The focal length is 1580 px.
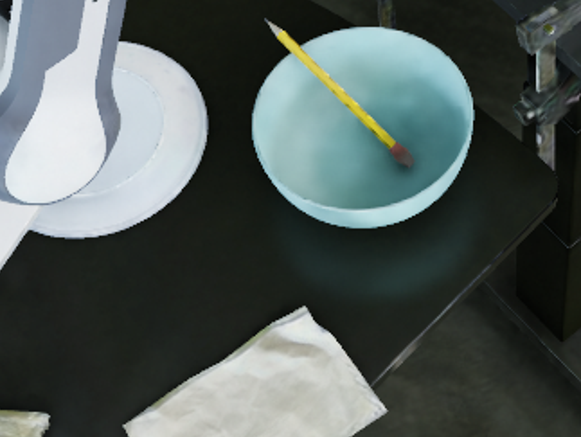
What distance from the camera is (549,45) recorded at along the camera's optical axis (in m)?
1.159

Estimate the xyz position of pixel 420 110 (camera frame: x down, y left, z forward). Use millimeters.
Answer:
(-87, -104, 1269)

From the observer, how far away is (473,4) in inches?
86.11

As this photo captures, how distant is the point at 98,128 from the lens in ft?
3.144

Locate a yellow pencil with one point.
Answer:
(339,92)

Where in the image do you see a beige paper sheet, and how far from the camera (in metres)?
(265, 398), 1.172 metres

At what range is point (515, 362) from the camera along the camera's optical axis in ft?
6.270

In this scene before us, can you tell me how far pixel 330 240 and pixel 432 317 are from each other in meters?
0.105

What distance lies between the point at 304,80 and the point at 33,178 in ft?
1.204

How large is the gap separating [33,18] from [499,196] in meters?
0.476

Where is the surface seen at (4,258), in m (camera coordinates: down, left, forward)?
(0.026, 0.189, 1.064)

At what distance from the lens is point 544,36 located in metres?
1.144

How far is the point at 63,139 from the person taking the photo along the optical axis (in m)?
0.944

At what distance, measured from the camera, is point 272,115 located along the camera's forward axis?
1.253 m

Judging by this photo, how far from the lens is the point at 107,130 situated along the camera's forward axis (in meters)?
0.967
